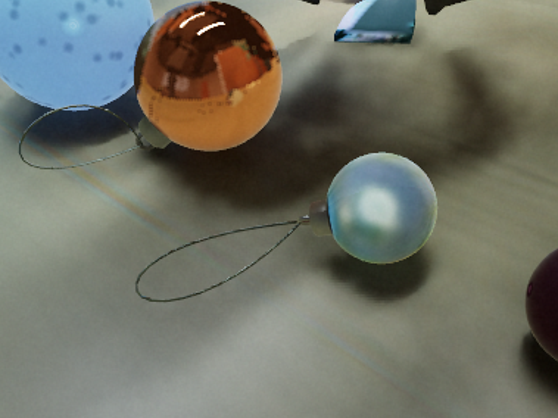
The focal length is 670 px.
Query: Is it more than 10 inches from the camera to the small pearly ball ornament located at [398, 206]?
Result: No.
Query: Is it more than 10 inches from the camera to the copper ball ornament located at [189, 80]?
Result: No.
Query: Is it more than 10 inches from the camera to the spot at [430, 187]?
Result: No.
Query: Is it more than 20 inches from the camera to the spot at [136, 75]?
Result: No.
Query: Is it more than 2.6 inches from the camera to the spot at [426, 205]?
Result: Yes.
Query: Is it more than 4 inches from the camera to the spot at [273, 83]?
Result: Yes.
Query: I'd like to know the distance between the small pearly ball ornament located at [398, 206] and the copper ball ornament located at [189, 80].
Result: About 2.9 inches.
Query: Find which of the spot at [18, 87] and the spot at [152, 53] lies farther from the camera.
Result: The spot at [18, 87].
